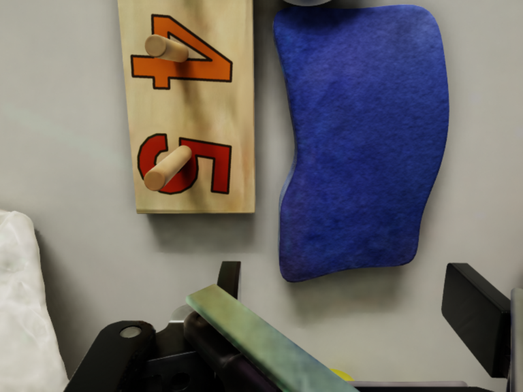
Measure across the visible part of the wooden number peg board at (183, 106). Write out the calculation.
Physical span ~ 5.3 cm
Edge pixels: (127, 107), (254, 105)
Span in pixels = sqrt((254 - 127)**2 + (107 - 105)**2) = 127 px
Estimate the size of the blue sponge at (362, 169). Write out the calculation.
Physical span ~ 10.8 cm
Edge pixels: (359, 8), (365, 268)
Span in pixels = sqrt((365 - 359)**2 + (268 - 8)**2) = 260 px
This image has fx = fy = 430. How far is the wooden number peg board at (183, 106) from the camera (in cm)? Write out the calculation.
Distance from the camera = focal length * physical span / span in pixels = 430 * 5.3 / 127 = 17.9 cm
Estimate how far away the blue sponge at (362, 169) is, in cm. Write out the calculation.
Distance from the camera = focal length * physical span / span in pixels = 430 * 10.8 / 260 = 17.9 cm
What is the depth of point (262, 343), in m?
0.089
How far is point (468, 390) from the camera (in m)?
0.090
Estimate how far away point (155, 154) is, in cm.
18.3
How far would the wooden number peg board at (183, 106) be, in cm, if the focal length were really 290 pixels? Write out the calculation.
Distance from the camera = focal length * physical span / span in pixels = 290 * 5.3 / 127 = 12.1 cm
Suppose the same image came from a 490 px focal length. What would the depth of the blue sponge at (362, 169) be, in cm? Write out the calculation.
Distance from the camera = focal length * physical span / span in pixels = 490 * 10.8 / 260 = 20.4 cm
